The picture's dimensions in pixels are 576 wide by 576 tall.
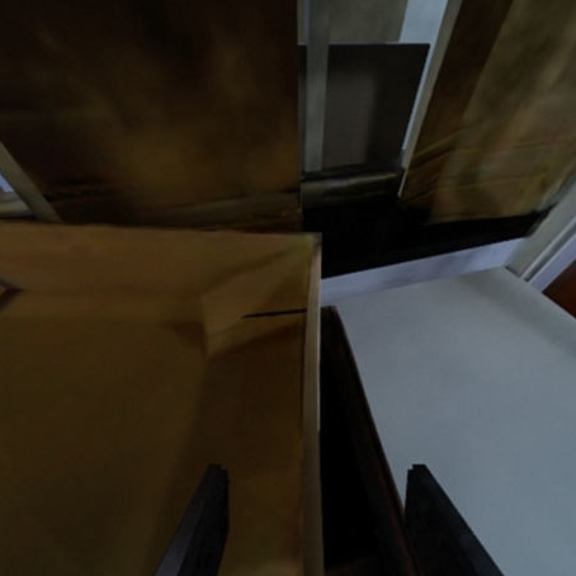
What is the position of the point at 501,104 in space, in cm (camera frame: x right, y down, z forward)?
(27.4, -23.3, 30.7)

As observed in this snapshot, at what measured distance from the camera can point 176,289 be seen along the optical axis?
229 millimetres

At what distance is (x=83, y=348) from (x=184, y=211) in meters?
0.142

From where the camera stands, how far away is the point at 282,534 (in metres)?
0.126

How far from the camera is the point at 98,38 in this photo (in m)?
0.162

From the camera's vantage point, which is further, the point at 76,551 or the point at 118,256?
the point at 118,256

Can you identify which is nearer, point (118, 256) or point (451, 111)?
point (118, 256)

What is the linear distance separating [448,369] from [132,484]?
315 millimetres

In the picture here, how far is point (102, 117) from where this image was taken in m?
0.187

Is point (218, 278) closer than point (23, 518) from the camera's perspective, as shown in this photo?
No

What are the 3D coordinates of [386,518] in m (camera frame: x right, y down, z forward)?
(0.065, 0.151, 0.153)

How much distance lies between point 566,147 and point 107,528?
0.648m

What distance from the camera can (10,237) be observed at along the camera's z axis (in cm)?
16.1

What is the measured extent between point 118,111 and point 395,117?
1.479 feet

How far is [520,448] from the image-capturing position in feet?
0.734

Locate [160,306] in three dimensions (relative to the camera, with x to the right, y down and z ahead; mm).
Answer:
(-113, 17, 223)

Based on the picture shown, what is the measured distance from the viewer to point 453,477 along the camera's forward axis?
0.211 metres

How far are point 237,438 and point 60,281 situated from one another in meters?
0.201

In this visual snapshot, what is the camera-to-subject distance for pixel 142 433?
0.149 m

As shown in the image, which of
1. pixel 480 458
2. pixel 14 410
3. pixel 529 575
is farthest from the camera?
pixel 480 458

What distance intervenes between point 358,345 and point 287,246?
19.8 centimetres

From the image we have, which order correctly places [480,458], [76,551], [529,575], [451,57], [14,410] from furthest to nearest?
[451,57] > [480,458] > [529,575] > [14,410] > [76,551]

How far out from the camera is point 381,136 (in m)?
0.464
